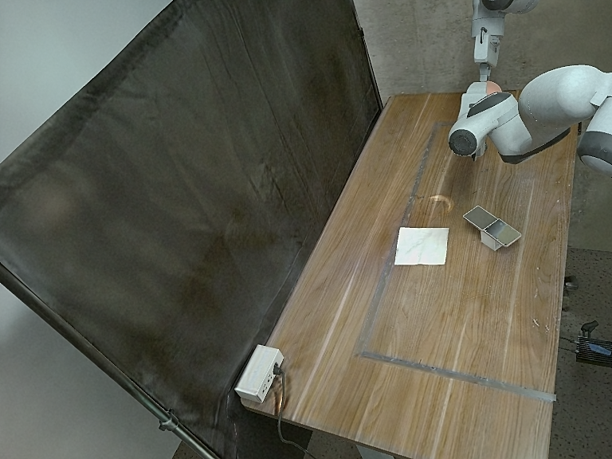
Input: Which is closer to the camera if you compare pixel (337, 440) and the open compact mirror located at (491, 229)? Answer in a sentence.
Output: The open compact mirror located at (491, 229) is in front.
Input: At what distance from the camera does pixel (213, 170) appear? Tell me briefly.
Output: Close to 4 ft.
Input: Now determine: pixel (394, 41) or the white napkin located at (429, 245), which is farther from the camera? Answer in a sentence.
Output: I think pixel (394, 41).
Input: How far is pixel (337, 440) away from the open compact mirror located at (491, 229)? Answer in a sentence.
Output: That's roughly 4 ft.
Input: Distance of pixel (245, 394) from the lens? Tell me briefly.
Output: About 4 ft from the camera.
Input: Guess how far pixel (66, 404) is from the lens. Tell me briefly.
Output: Roughly 6 ft.
